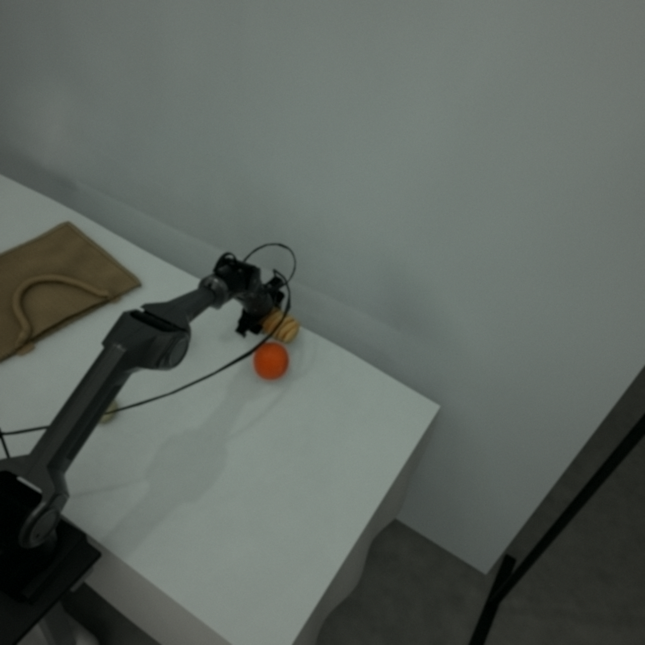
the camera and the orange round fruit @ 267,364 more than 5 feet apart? No
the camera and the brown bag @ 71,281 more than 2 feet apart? Yes
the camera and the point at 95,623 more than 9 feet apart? No
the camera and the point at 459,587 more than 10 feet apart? No
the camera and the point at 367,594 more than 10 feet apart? No
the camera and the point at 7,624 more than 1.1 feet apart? Yes
